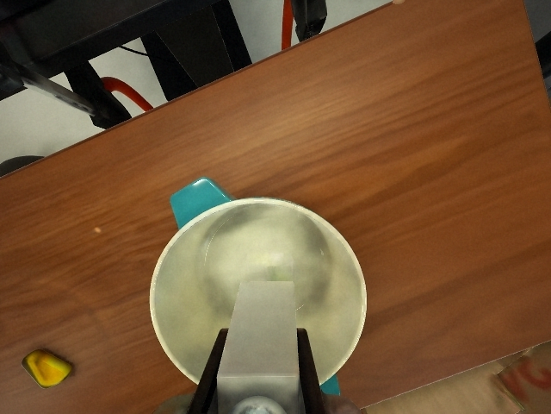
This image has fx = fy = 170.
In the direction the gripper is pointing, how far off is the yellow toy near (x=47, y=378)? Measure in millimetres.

Around 64 millimetres to go.

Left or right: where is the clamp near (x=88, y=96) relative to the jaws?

Confirmed: left.

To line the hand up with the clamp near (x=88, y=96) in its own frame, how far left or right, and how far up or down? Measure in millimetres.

Move 202 millimetres to the left and 183 millimetres up.

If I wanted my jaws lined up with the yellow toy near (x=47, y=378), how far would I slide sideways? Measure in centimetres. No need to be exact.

20 centimetres to the left, more or less.

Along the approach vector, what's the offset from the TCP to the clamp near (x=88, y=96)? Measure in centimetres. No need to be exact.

Approx. 12 centimetres.

